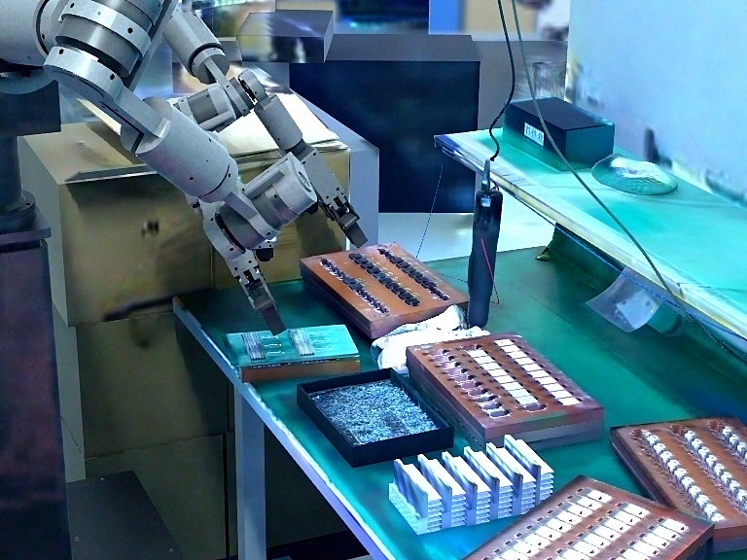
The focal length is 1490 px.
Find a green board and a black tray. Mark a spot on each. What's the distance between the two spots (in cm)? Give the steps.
Green board: at (340, 340), depth ≈ 234.8 cm
Black tray: at (404, 447), depth ≈ 206.1 cm
Difference in the image plane ≈ 16.5 cm
Depth difference = 234.8 - 206.1 = 28.7 cm
Distance = sqrt(difference in the image plane^2 + depth difference^2) = sqrt(16.5^2 + 28.7^2) = 33.1 cm
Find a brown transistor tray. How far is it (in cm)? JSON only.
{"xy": [371, 298], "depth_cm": 246.8}
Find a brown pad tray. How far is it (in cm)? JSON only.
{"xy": [470, 384], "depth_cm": 217.1}
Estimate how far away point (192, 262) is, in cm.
265.0
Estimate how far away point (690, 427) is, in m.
2.086
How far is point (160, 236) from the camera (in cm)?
260.9
